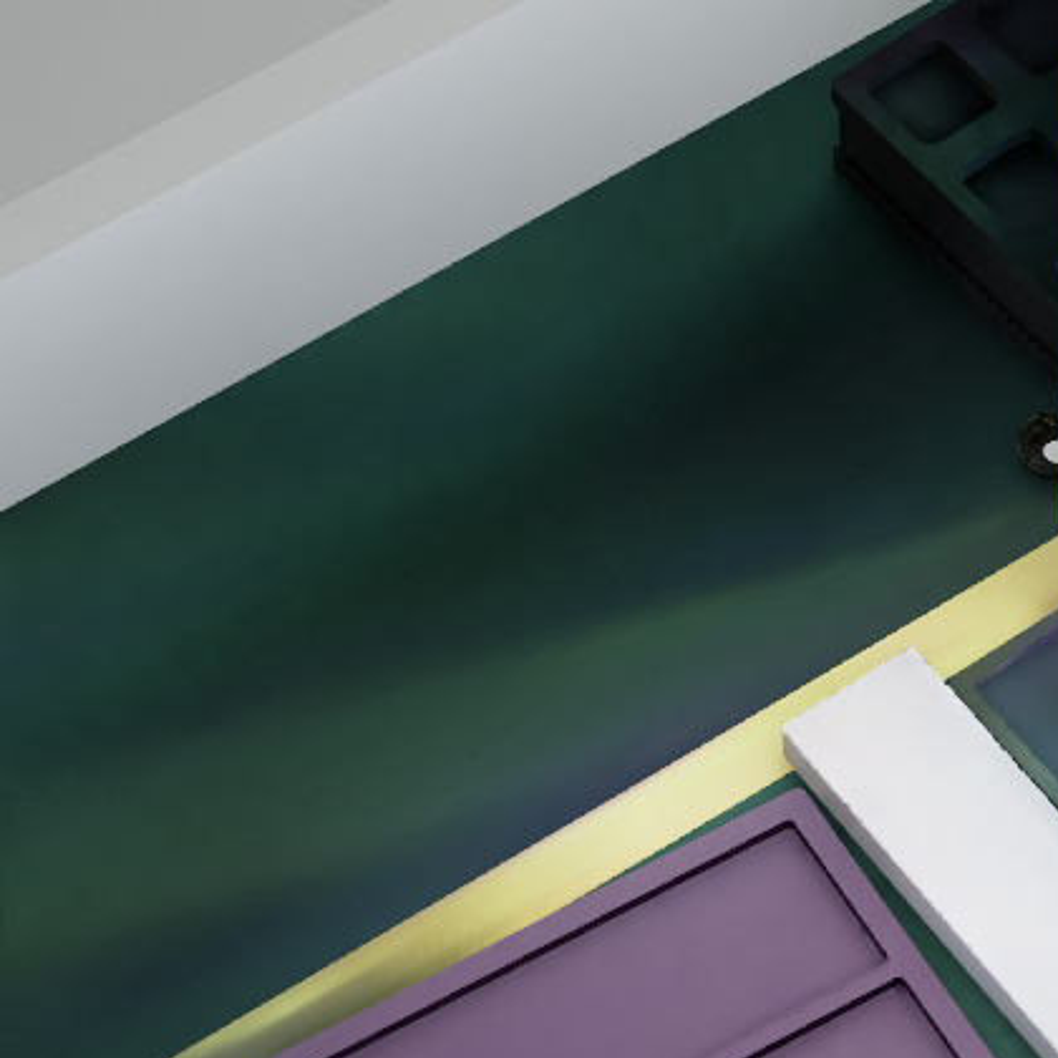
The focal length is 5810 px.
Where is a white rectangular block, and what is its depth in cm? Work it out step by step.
Position in the image: (855, 746)
Opposite edges: (924, 919), (1055, 807)
Span in the image = sqrt((1055 - 924)**2 + (919 - 807)**2) = 172 px
True span ~ 8.6 cm
Depth = focal length * true span / span in the image = 5810 * 8.6 / 172 = 290.5 cm
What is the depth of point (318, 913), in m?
2.872
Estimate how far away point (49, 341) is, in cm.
237.1
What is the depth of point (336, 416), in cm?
304.4
